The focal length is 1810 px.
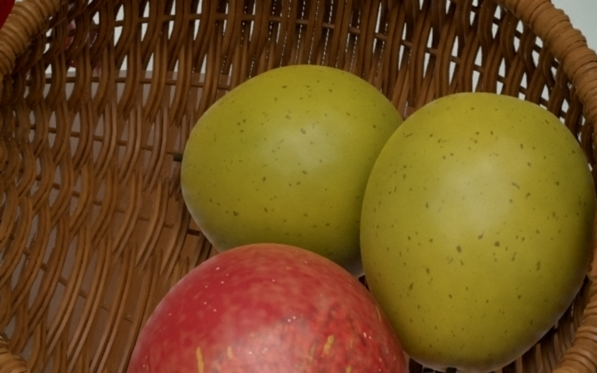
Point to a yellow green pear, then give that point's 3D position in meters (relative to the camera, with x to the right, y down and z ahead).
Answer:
(443,248), at (0.033, 0.014, 0.419)

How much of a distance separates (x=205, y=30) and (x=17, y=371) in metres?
0.15

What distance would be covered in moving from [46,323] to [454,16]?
0.14 meters

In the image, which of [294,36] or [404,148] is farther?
[294,36]

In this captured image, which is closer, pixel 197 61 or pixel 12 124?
pixel 12 124

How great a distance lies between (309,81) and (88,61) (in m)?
0.06

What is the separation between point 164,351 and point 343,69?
129 mm

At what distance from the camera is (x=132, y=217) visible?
0.49m

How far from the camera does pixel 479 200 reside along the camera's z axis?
1.373 feet

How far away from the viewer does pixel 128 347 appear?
47.3 centimetres

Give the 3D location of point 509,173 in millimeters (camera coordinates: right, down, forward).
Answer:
(49, -3, 421)

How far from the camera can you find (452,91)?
50.3 cm

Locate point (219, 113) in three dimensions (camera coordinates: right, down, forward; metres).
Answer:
(-0.021, -0.019, 0.473)

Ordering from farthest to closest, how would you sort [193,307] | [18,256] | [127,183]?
[127,183], [18,256], [193,307]

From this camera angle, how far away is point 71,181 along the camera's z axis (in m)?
0.48

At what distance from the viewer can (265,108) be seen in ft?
1.52

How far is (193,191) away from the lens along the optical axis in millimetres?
474

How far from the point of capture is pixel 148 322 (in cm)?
43.1
